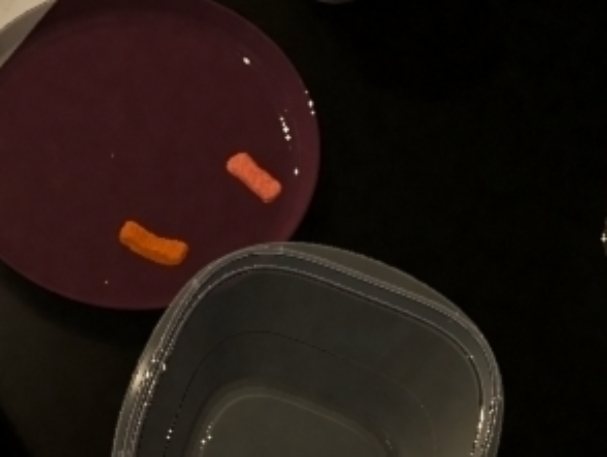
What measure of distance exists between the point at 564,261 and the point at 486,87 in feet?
0.360

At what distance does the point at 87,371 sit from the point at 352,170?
0.176 metres

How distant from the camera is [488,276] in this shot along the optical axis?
0.884 meters

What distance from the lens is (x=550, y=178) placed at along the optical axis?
914mm

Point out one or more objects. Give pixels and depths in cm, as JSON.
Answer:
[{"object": "purple plate", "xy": [85, 120], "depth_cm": 88.8}]

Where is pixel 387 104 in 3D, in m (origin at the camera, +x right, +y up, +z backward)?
(0.045, 0.067, -0.921)

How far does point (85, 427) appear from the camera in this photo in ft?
2.697

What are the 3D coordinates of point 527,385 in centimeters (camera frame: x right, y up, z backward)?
(11.4, -8.0, -86.0)

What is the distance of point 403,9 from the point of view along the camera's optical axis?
949 millimetres

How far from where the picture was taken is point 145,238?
0.857 m

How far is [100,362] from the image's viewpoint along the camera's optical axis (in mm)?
837

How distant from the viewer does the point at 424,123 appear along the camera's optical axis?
3.014ft

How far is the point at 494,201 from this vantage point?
2.964 ft
